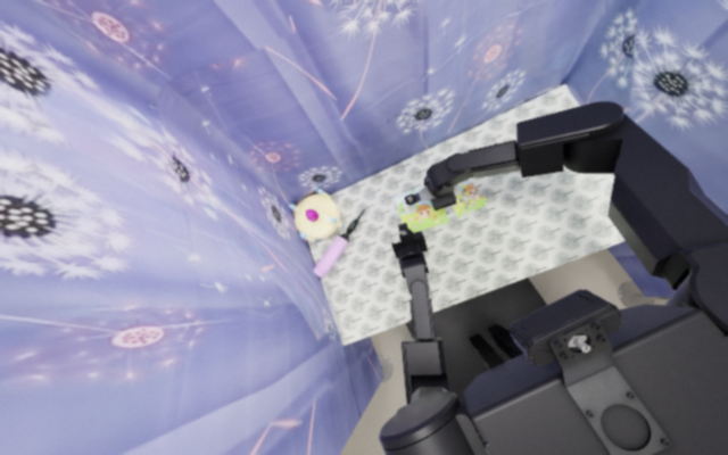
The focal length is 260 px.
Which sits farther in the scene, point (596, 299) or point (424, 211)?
point (424, 211)

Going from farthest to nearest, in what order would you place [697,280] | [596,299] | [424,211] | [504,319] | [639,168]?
[504,319]
[424,211]
[639,168]
[697,280]
[596,299]

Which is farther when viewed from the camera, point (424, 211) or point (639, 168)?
point (424, 211)

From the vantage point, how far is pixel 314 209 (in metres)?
0.94

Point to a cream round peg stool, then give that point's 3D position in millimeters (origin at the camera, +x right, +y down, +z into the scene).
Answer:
(327,221), at (-128, -22, 915)

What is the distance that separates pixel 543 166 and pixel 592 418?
0.46 metres

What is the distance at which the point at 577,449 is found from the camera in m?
0.27

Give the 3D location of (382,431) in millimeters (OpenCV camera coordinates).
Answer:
(25, 276, 358)

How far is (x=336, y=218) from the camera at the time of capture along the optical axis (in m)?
0.90

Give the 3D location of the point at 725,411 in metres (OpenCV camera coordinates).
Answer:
(0.337, 0.171, 0.247)

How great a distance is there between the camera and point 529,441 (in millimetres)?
278

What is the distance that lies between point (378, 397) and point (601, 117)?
1568mm

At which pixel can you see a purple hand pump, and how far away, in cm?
[340, 245], 90.4 cm

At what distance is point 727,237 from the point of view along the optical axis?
31.8 centimetres

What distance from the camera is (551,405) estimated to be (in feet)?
0.92

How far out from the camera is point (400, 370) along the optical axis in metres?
1.48

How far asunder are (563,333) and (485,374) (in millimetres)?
177

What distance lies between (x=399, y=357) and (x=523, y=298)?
732 mm

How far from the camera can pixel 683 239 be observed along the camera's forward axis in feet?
1.11
